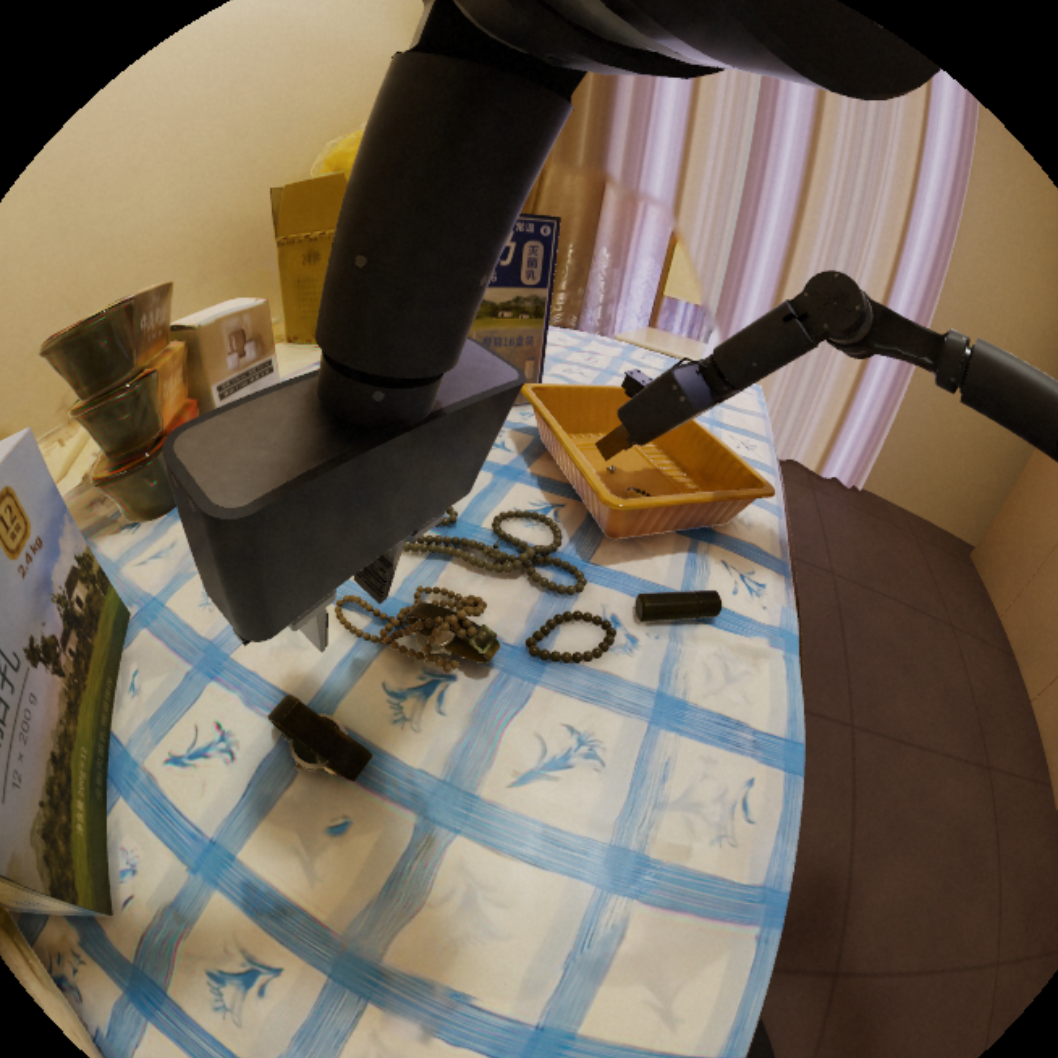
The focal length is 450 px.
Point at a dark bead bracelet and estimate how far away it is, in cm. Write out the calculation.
Position in the image: (609, 639)
Endpoints: (532, 636), (614, 636)
Apparent size = 614 - 532 = 82 px
Physical size ~ 6.3 cm
Depth = focal length * physical size / apparent size = 450 * 6.3 / 82 = 34.6 cm
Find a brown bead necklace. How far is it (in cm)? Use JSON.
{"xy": [481, 605], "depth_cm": 31.6}
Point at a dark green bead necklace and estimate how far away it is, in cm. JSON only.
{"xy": [533, 554], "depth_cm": 39.2}
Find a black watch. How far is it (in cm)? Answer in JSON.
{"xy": [321, 735], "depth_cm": 24.1}
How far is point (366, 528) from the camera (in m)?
0.158
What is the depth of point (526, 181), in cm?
8.0
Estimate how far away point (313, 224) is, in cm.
66.3
